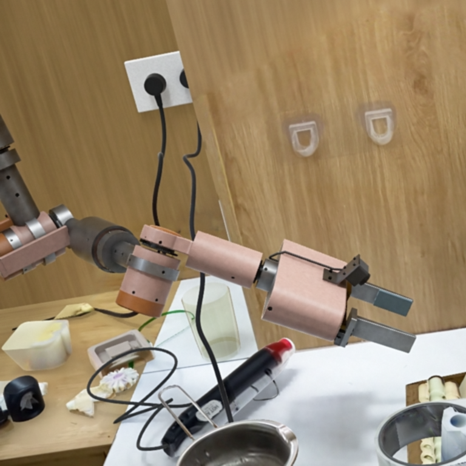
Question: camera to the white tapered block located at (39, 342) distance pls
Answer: Roughly 143.0 cm from the viewpoint.

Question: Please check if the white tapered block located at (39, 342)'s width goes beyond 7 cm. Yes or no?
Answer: yes

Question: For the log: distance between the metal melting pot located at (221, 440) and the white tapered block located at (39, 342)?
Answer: They're about 57.2 cm apart.

